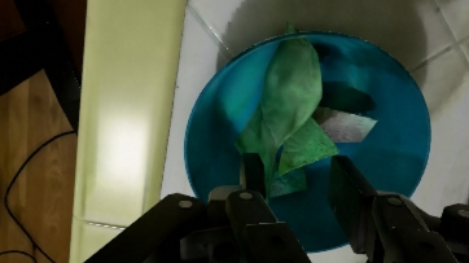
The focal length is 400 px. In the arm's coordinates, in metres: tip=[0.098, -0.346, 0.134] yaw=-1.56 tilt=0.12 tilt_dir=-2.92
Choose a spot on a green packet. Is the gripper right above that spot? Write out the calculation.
Green packet: pixel (297, 114)
Where the gripper would land: (276, 130)
Error right in the image ≈ 0.009 m
Error up in the image ≈ 0.011 m
Image right, in the arm's axes = (cos(yaw), sin(yaw)) = (cos(-1.56), sin(-1.56)) = (0.011, -1.000)
Image up, in the arm's axes = (-sin(yaw), cos(yaw)) = (1.000, 0.011)
Move = error right × image right + error up × image up = 0.009 × (0.011, -1.000) + 0.011 × (1.000, 0.011) = (0.011, -0.009) m
Target = tip + move = (0.098, -0.346) + (0.011, -0.009) = (0.109, -0.355) m
Length of the move = √(0.011² + (-0.009)²) = 0.014 m
Lined up (within 0.02 m)? 0.014 < 0.02, so yes
